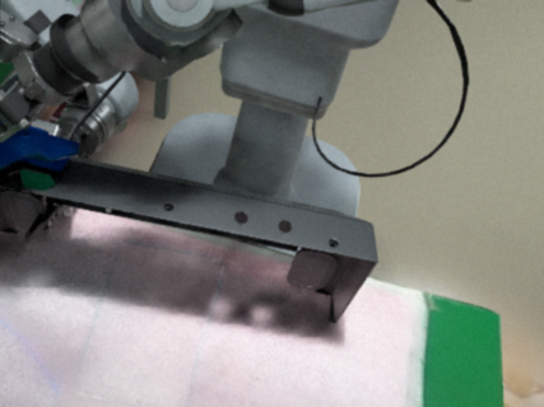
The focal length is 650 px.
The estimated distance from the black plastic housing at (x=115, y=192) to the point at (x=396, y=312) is 0.44 m.
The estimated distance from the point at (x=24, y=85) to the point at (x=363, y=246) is 0.39 m.
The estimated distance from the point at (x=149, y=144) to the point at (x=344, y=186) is 0.71 m.
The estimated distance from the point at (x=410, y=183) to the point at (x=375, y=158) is 0.16 m.
